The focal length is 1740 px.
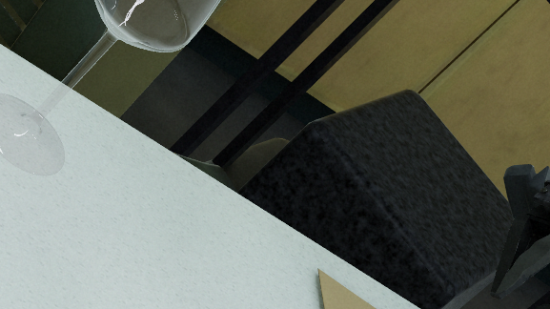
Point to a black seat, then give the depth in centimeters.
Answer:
[75, 33], 139.1 centimeters

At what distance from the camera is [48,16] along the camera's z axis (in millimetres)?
1399

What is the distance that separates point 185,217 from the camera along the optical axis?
134.8cm

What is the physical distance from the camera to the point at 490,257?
2.690m

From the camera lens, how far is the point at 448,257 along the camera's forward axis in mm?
2592

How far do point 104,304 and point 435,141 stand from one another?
1678 mm

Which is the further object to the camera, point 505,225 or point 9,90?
point 505,225

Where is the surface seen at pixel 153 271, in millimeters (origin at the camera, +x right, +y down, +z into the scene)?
(-89, 85, 1272)

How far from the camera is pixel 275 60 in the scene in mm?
2509

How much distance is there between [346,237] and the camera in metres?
2.594

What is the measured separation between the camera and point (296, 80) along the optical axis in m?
2.791

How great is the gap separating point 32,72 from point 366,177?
4.237 feet

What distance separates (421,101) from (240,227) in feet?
5.056

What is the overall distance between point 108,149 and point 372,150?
1.346 meters

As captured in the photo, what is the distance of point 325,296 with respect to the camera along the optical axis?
140.2 centimetres

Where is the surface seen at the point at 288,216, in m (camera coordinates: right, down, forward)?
(0.020, 0.095, 2.633)

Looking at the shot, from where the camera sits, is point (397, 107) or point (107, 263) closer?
point (107, 263)

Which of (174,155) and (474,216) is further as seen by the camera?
(474,216)
